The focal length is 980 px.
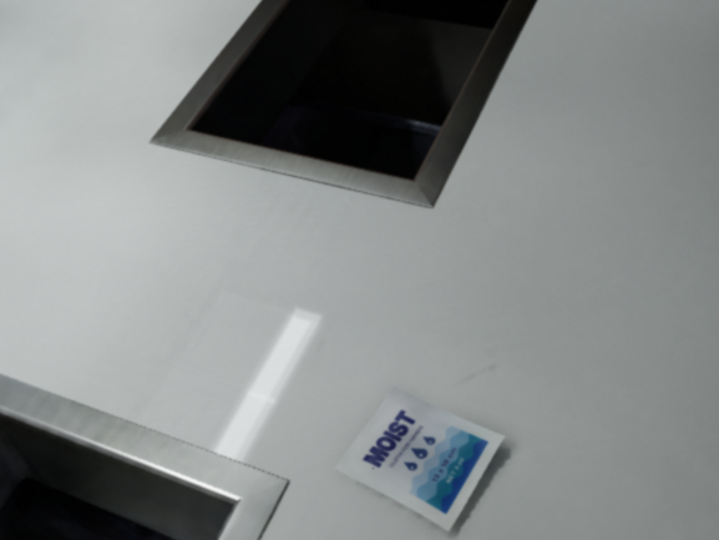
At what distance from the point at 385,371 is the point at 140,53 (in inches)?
12.74

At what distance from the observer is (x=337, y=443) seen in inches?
17.82

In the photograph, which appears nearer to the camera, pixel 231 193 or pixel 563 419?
pixel 563 419

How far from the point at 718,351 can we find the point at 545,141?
167 millimetres

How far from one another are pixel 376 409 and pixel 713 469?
149mm

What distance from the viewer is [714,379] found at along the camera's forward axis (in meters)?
0.461

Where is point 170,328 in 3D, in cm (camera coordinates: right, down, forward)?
(-9.9, 3.1, 50.5)

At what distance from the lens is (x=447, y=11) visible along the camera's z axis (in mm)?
785

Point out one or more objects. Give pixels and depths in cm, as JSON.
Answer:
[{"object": "blue white wipe packet", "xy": [408, 434], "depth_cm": 44.9}]

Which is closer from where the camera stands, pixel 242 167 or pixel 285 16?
pixel 242 167

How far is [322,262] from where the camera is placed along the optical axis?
528 mm

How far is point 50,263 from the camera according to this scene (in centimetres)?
54.3

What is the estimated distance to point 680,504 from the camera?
0.421 meters

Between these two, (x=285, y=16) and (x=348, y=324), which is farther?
(x=285, y=16)

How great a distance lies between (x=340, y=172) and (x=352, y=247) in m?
0.059

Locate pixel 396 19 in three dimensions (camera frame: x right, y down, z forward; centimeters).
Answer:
(3.5, -23.4, 91.0)

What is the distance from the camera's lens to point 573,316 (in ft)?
1.611

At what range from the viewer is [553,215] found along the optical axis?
1.764ft
